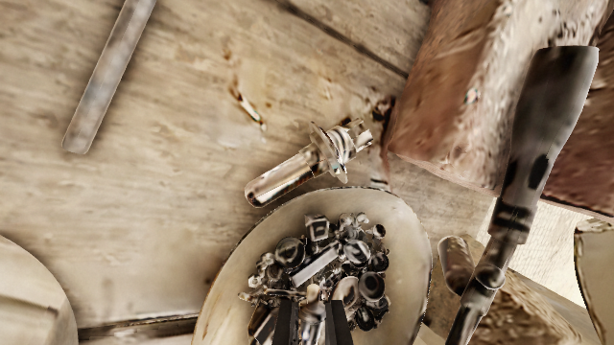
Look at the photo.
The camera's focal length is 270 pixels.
| the headlight bulb at (340, 145) vertical displacement from end effector boresight, wrist camera (millimetres; use signs: + is down) | -101 |
| the small round dark fastener at (372, 284) or the small metallic block at (321, 226) nearest fingertips | small metallic block |
| viewer distance to the headlight bulb at (340, 145) (millimetres) | 147 |
